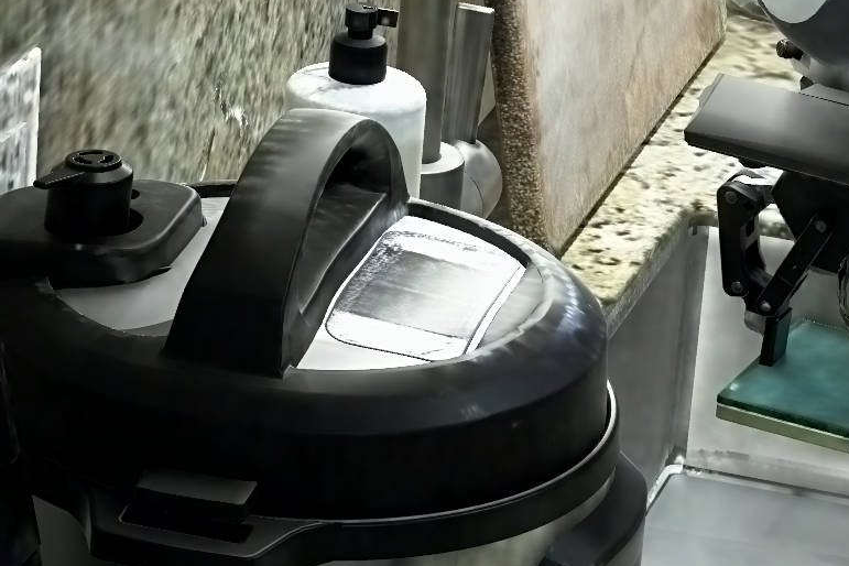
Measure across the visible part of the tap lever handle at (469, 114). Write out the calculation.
Real span: about 8.3 cm
Opposite edges: (464, 3), (472, 179)
Span in the image = sqrt((472 - 464)^2 + (179 - 3)^2) = 176 px
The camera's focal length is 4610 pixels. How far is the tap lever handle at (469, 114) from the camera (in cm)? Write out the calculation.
Distance = focal length * real span / span in the image = 4610 * 8.3 / 176 = 217.4 cm
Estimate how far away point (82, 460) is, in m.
1.55
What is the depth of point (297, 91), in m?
1.98
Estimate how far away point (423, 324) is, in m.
1.60
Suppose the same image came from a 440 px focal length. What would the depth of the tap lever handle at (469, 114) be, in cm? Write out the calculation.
Distance = focal length * real span / span in the image = 440 * 8.3 / 176 = 20.8 cm
